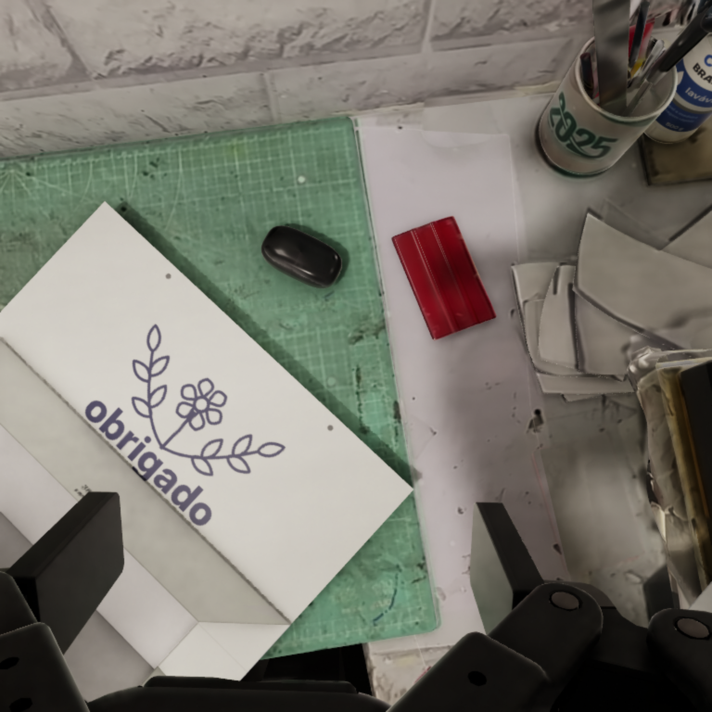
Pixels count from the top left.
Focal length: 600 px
Is the camera more than 30 inches away from the dark pen seen at (639, 32)?
Answer: no
Is the camera more than 49 inches away from the red ridged rectangle seen at (454, 286)?
Answer: no
Is the camera more than 10 inches away from the black rounded gadget seen at (291, 243)?
Answer: yes
Is the camera more than 30 inches away from the surface at (17, 533)?
Answer: no
Is the camera more than 30 inches away from the surface at (317, 258)?
Answer: no
Is the camera more than 40 inches away from the surface at (343, 405)?
Answer: no
